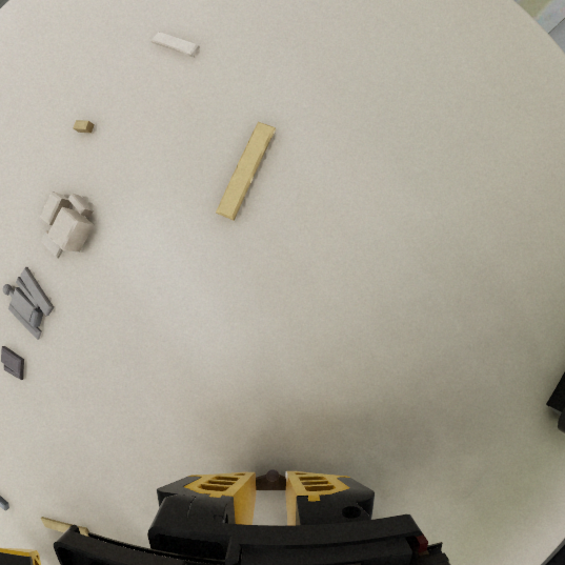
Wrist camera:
The picture puts the long flat tan block located at <254, 153> at a depth of 15.2 centimeters.
The z-distance from the camera to the large beige block located at <79, 227> is 14.9 centimeters.
From the lens, point <383, 107> is about 15.3 centimeters away.
When point <243, 527> and point <531, 470> are compared by distance to the camera, the closer is point <243, 527>.
The picture puts point <213, 157> at a depth of 15.8 centimeters.
